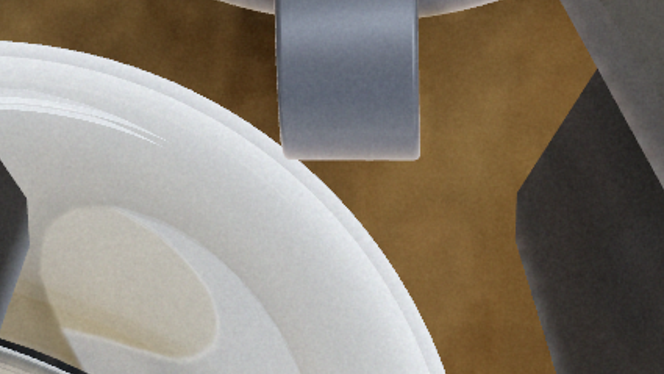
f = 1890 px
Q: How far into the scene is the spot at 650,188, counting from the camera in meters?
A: about 0.092 m
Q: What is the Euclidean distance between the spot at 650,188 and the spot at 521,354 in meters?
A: about 0.164 m
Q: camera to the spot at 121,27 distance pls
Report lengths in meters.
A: about 0.246 m
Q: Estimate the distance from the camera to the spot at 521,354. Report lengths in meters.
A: about 0.255 m
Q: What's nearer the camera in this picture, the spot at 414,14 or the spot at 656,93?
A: the spot at 656,93
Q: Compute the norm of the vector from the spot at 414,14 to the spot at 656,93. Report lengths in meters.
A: about 0.061 m
